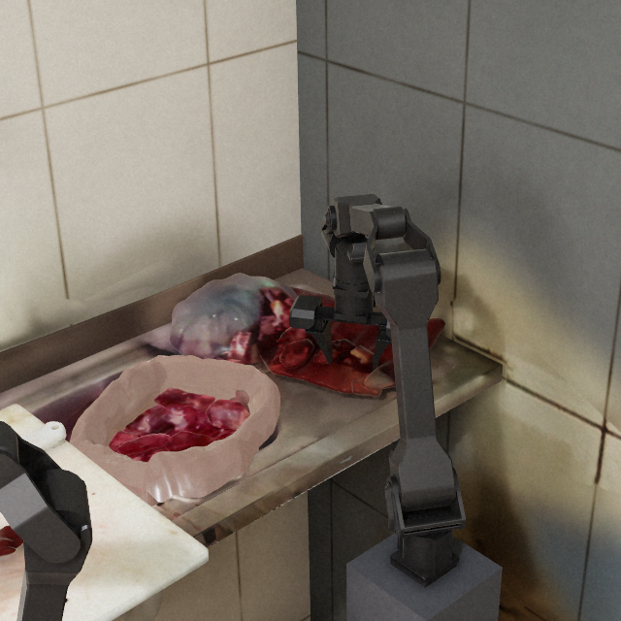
Pixel (318,211) sits 7.0 feet from the camera.
The camera sees pixel (66,411) at a depth of 6.1 feet.
Straight-line distance, pixel (488,461) to pixel (318,211): 1.8 feet.
Looking through the camera, pixel (488,461) is about 6.6 feet away.
Between pixel (454,551) and pixel (165,417), the lens is nearest to pixel (454,551).
The estimated distance from pixel (443,245) to pixel (582,453) is 1.3 feet.
The estimated depth of pixel (443,245) from the camera is 6.3 feet.
The camera is separated from pixel (582,453) by 6.1 feet.
